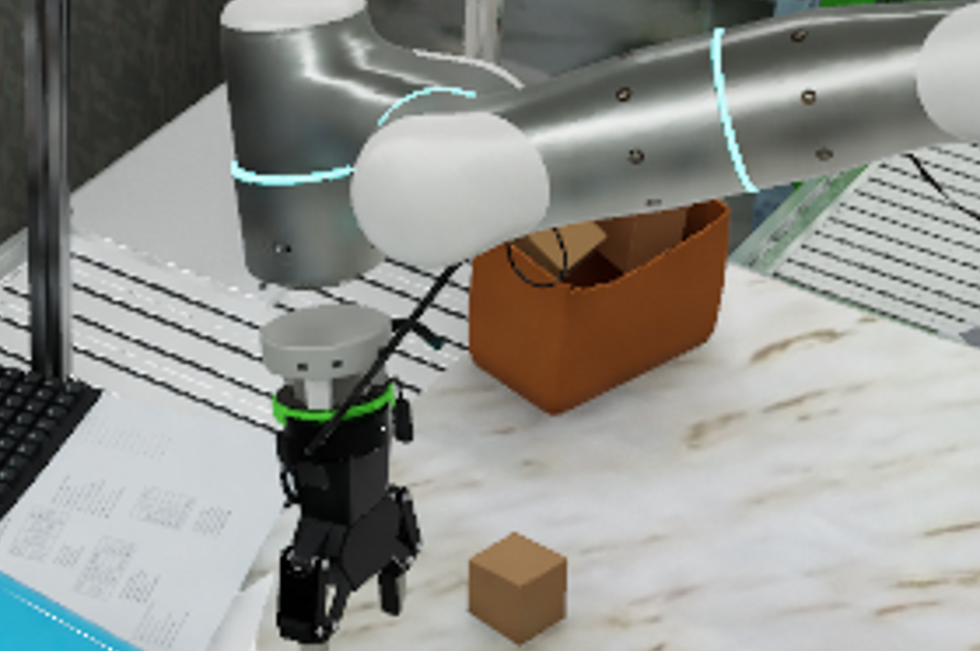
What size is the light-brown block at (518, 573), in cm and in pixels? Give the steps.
Actual size ≈ 8.4 cm
Edge pixels: (514, 643), (521, 536)
Size in the image = √((521 - 514)² + (643 - 536)²) = 107 px
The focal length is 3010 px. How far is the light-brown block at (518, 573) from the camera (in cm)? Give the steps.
Depth = focal length · actual size / size in the image = 3010 · 8.4 / 107 = 236.3 cm
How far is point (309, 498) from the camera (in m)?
2.09
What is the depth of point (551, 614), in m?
2.32
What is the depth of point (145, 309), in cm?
269.4
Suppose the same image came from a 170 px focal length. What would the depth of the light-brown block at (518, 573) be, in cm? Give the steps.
Depth = focal length · actual size / size in the image = 170 · 8.4 / 107 = 13.3 cm
